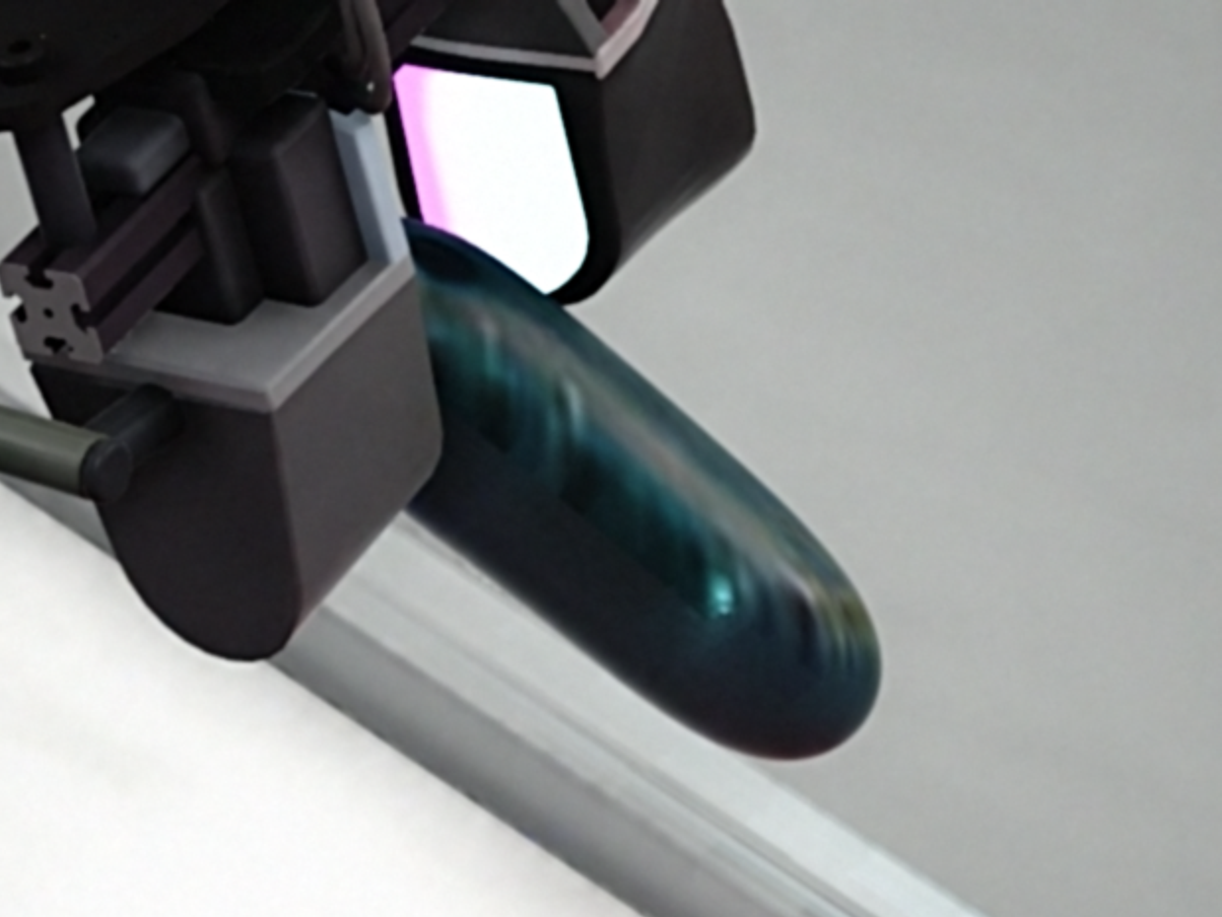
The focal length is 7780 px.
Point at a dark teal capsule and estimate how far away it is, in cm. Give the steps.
Position in the image: (582, 456)
Endpoints: (525, 609), (681, 408)
Size in pixels = √((681 - 525)² + (609 - 408)²) = 254 px
Real size ≈ 2.5 cm
Distance from the camera = focal length × real size / size in pixels = 7780 × 2.5 / 254 = 76.6 cm
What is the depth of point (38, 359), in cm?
72.9
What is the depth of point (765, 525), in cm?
76.2
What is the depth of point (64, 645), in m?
0.855
